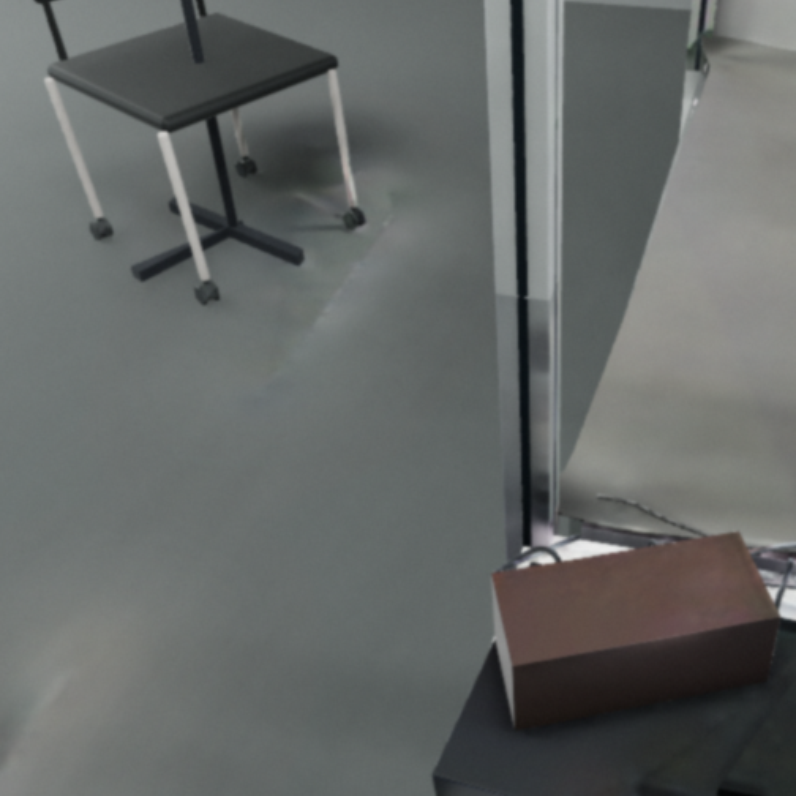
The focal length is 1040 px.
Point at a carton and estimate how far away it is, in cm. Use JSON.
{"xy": [547, 626], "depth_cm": 68.8}
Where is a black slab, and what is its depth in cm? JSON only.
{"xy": [602, 774], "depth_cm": 68.1}
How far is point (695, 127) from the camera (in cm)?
153.8
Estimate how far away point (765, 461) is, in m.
0.97
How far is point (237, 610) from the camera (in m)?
1.79
